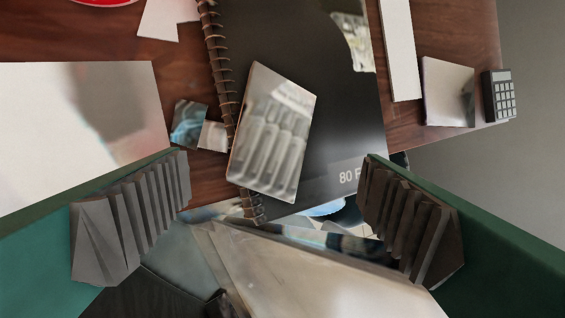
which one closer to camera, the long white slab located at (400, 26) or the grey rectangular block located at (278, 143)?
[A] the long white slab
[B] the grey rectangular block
B
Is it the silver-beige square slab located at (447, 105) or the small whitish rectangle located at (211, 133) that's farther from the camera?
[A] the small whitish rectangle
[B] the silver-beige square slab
B
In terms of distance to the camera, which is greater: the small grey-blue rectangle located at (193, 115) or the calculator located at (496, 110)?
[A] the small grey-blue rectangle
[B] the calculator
B
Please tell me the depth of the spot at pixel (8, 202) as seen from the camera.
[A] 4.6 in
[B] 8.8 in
A
